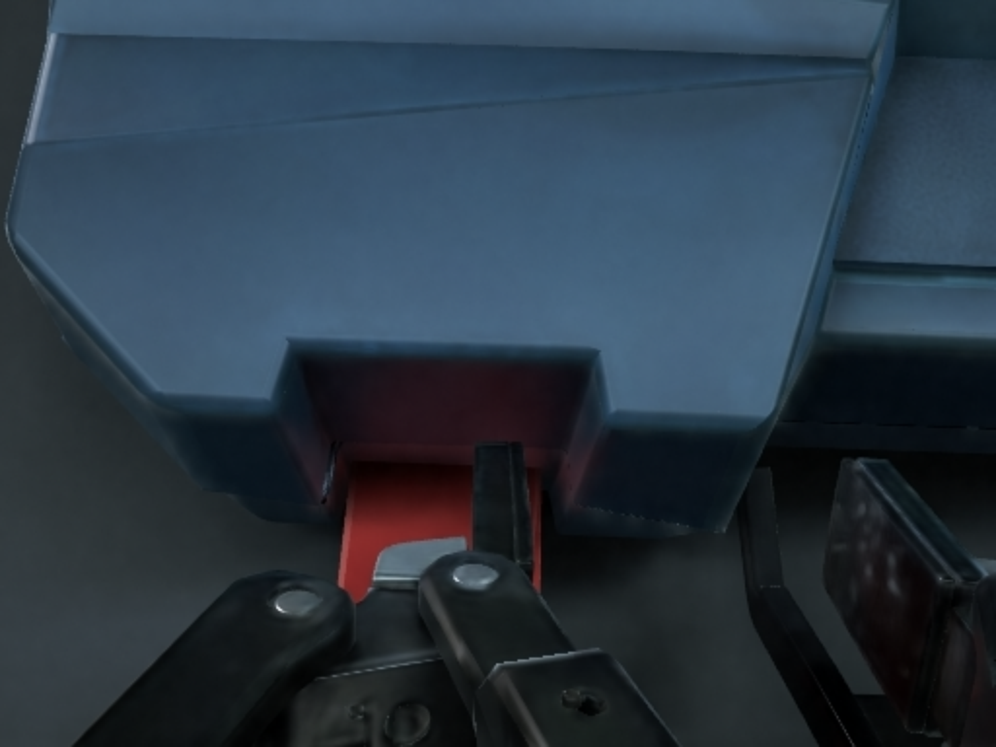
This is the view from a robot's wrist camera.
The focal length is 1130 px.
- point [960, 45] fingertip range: 9 cm.
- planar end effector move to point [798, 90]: Right 2 cm; up 6 cm.
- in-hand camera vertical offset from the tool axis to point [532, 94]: Up 6 cm.
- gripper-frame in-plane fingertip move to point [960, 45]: Right 5 cm; up 6 cm.
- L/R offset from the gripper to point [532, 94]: Left 2 cm.
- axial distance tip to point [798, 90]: 2 cm.
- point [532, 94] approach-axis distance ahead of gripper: 2 cm.
